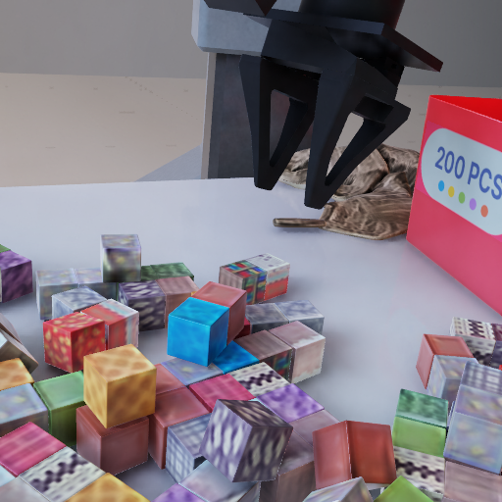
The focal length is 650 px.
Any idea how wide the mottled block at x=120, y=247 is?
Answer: approximately 2.1 centimeters
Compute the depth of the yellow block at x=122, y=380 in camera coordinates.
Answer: approximately 23.2 centimeters
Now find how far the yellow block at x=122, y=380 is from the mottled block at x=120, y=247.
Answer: approximately 12.1 centimeters
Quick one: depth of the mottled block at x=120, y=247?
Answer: approximately 34.1 centimeters
